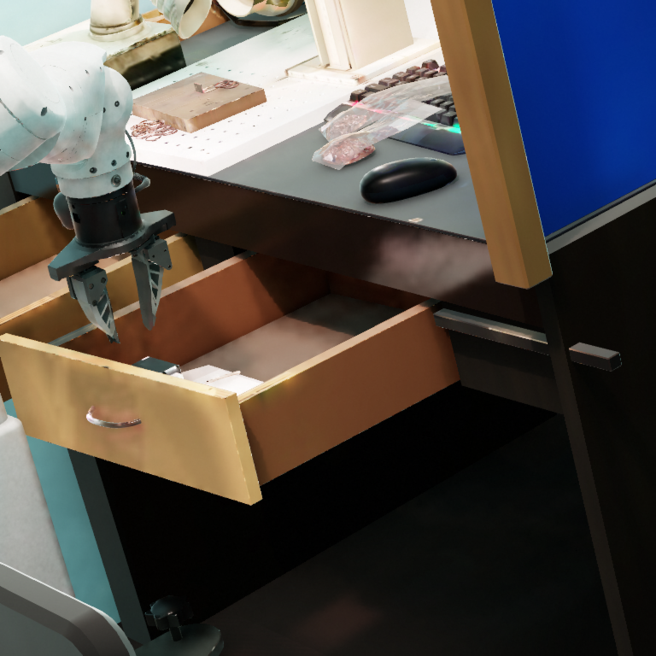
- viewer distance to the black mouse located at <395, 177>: 8 feet
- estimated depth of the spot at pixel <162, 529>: 11 feet
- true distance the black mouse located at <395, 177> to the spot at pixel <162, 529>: 3 feet
